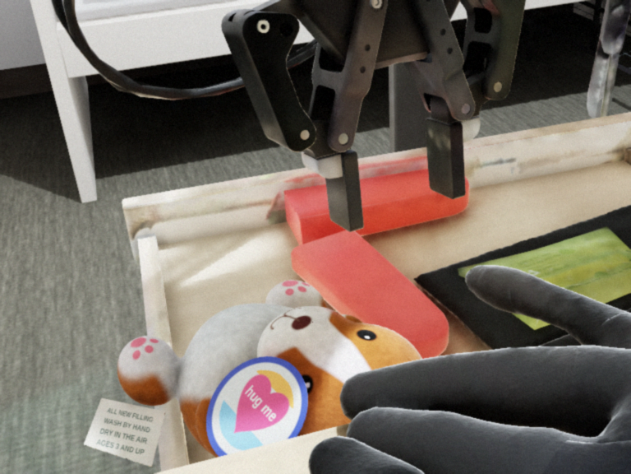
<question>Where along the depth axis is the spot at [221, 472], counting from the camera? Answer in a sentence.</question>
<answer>The distance from the camera to the spot at [221, 472] is 201 mm.</answer>
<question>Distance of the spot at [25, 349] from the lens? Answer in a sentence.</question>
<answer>The spot at [25, 349] has a depth from the camera of 1474 mm.</answer>
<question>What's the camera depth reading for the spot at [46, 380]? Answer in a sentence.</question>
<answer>The distance from the camera to the spot at [46, 380] is 1391 mm.</answer>
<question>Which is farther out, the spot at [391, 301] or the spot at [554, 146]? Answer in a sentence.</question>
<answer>Of the spot at [391, 301] and the spot at [554, 146], the one with the larger depth is the spot at [554, 146].</answer>
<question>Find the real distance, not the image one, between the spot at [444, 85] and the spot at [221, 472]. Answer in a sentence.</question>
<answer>The distance from the spot at [444, 85] to the spot at [221, 472] is 207 mm.</answer>
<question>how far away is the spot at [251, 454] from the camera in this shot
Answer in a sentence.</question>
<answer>Measured from the camera, the spot at [251, 454] is 206 mm away.</answer>
